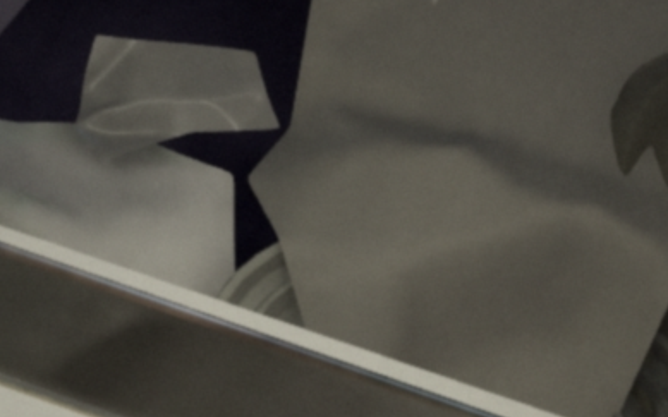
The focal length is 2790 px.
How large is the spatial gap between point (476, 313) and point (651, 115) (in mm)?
56

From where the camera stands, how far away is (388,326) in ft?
1.826

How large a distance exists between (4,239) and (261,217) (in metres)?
0.350

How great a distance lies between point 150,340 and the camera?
1.184 ft

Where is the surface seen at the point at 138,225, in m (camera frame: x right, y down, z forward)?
(-0.041, 0.004, 0.580)

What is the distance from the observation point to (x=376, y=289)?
553 millimetres

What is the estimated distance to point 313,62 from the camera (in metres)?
0.603

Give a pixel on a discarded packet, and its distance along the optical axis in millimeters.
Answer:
[153, 81], 591 millimeters

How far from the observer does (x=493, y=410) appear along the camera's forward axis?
0.362 metres

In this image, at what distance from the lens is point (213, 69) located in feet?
1.941

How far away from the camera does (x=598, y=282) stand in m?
0.561

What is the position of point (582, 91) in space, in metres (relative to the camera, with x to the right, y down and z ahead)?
(0.052, -0.025, 0.587)

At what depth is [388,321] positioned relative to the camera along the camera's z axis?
55.6 centimetres

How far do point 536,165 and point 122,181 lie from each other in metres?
0.090
